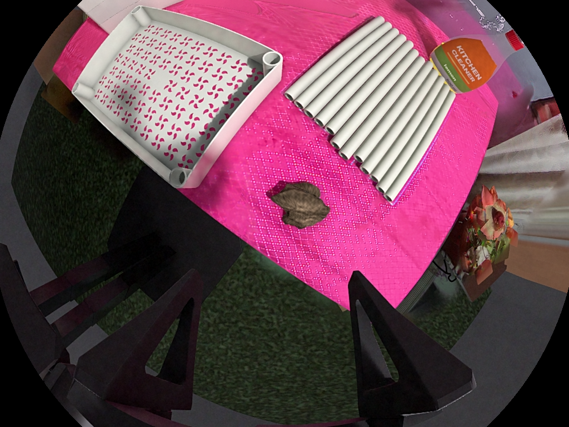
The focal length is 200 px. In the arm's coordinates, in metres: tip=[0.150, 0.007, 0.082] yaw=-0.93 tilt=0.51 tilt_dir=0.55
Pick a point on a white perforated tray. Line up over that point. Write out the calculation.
White perforated tray: at (229, 43)
Going straight down, the gripper lands at: (274, 221)
Offset right in the image ≈ -0.070 m
Offset up in the image ≈ 0.276 m
Image right, in the arm's axes = (cos(yaw), sin(yaw)) = (cos(-0.93), sin(-0.93)) = (0.598, -0.802)
Image up, in the arm's axes = (-sin(yaw), cos(yaw)) = (0.802, 0.598)
Move = offset right × image right + offset up × image up = -0.070 × (0.598, -0.802) + 0.276 × (0.802, 0.598) = (0.179, 0.221) m
New position = tip + move = (0.150, 0.007) + (0.179, 0.221) = (0.329, 0.228) m
Distance to move = √(0.179² + 0.221²) = 0.284 m
Already lined up (within 0.02 m)? 0.284 ≥ 0.02, so no
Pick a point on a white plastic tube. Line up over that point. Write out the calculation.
White plastic tube: at (398, 40)
Going straight down, the gripper lands at: (274, 221)
Offset right in the image ≈ 0.223 m
Offset up in the image ≈ 0.329 m
Image right, in the arm's axes = (cos(yaw), sin(yaw)) = (cos(-0.93), sin(-0.93)) = (0.598, -0.802)
Image up, in the arm's axes = (-sin(yaw), cos(yaw)) = (0.802, 0.598)
Move = offset right × image right + offset up × image up = 0.223 × (0.598, -0.802) + 0.329 × (0.802, 0.598) = (0.397, 0.018) m
New position = tip + move = (0.150, 0.007) + (0.397, 0.018) = (0.547, 0.025) m
Distance to move = √(0.397² + 0.018²) = 0.397 m
Already lined up (within 0.02 m)? 0.397 ≥ 0.02, so no
